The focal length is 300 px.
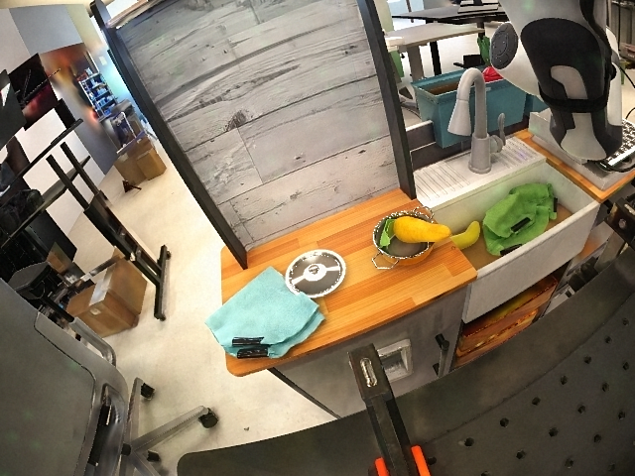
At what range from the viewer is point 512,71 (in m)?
0.279

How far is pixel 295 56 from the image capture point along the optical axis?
373 mm

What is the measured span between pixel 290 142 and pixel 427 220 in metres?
0.251

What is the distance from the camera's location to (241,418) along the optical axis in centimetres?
88.2

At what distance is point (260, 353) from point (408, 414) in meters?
0.257

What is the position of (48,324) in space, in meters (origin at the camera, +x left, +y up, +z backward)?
(0.606, -0.195, -0.461)

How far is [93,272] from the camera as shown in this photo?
1.203m

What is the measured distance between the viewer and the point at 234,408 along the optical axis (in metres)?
0.917

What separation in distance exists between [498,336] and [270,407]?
74.9 cm

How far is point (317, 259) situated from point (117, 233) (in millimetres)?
1184

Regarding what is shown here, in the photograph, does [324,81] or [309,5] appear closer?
[309,5]

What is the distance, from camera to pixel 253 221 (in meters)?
0.537

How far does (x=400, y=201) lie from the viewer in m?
0.538

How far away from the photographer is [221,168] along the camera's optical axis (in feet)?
1.503

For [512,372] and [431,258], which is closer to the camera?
[512,372]

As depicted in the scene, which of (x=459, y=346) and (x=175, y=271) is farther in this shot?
(x=175, y=271)

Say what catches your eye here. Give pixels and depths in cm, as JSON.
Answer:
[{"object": "silver lid", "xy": [319, 266], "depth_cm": 48.1}, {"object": "light teal cloth", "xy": [250, 312], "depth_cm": 45.0}, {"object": "gray faucet", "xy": [463, 89], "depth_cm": 37.5}, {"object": "green cloth", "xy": [536, 205], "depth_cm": 50.6}]

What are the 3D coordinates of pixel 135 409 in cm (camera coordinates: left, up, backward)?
(68.9, -64.7, -85.8)
